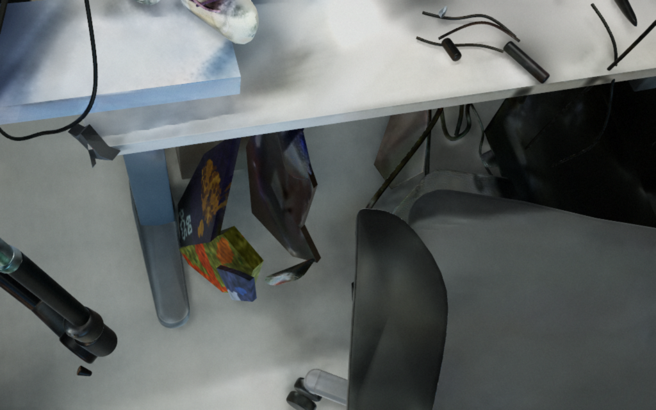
depth order point x=626, y=192 vs point x=166, y=282 - farther:
Point x=166, y=282.
depth to point x=403, y=179:
1.66 m.
nearer the camera, point x=17, y=303 or point x=570, y=341:
Point x=570, y=341.
